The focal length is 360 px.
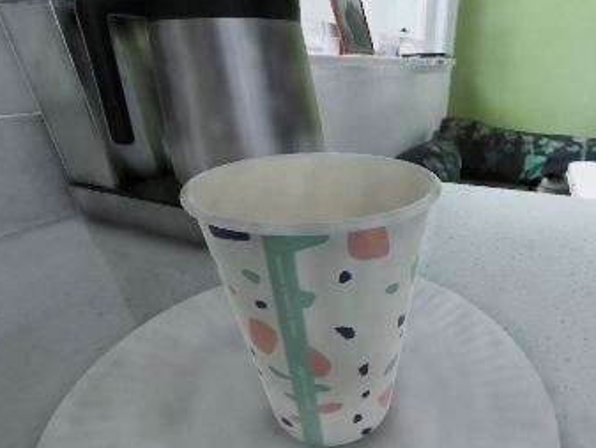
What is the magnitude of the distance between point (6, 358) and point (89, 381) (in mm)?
88

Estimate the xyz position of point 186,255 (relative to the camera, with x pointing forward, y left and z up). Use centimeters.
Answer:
(35.6, 9.4, -3.6)

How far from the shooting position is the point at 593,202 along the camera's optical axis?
0.40m

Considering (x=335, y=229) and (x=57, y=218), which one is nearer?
(x=335, y=229)

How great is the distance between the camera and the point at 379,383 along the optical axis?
0.13m

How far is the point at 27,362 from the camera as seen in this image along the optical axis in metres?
0.24

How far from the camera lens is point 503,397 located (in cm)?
14.5

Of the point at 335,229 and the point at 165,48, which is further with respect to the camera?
the point at 165,48

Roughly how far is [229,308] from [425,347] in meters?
0.13

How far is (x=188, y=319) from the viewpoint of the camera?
0.764 feet

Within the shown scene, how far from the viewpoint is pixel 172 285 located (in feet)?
1.00

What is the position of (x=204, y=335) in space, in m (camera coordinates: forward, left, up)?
(0.223, 0.053, -0.070)

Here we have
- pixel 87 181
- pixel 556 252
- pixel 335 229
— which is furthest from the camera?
pixel 87 181

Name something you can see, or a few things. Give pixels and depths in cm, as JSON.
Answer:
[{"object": "white speckled paper cup", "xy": [303, 324], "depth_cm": 11.2}, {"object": "steel coffee carafe", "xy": [246, 107], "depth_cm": 33.5}]

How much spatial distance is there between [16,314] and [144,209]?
0.14 m

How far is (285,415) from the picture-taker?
0.14 metres

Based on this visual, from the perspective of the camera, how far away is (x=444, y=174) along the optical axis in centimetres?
131.7

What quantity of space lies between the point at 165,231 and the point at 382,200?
0.29 m
